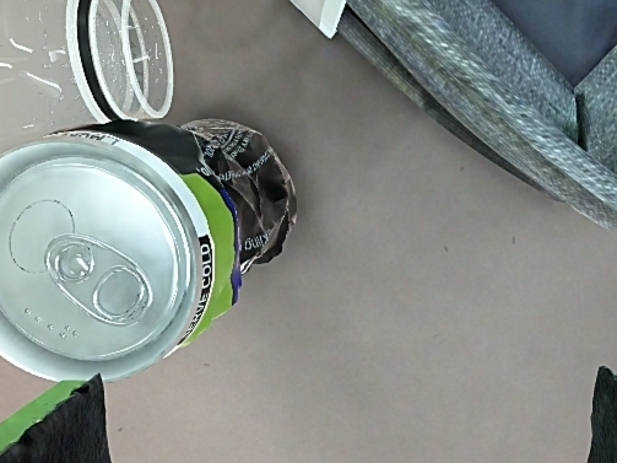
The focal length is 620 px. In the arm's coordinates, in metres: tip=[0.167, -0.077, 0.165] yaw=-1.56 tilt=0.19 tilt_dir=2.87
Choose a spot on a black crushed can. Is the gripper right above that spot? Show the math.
Black crushed can: pixel (135, 235)
Going straight down, the gripper lands at: (364, 213)
Gap right in the image ~ -0.047 m
Gap up in the image ~ 0.026 m (measured in the arm's xy plane; from this camera angle, the point appears below the landing spot)
Image right, in the arm's axes = (cos(yaw), sin(yaw)) = (cos(-1.56), sin(-1.56)) = (0.011, -1.000)
Image up, in the arm's axes = (-sin(yaw), cos(yaw)) = (1.000, 0.011)
Move = gap right * image right + gap up * image up = -0.047 * (0.011, -1.000) + 0.026 * (1.000, 0.011) = (0.025, 0.047) m
New position = tip + move = (0.167, -0.077) + (0.025, 0.047) = (0.192, -0.030) m
Distance to move = sqrt(0.025**2 + 0.047**2) = 0.053 m
Lined up (within 0.02 m)? 0.053 >= 0.02, so no
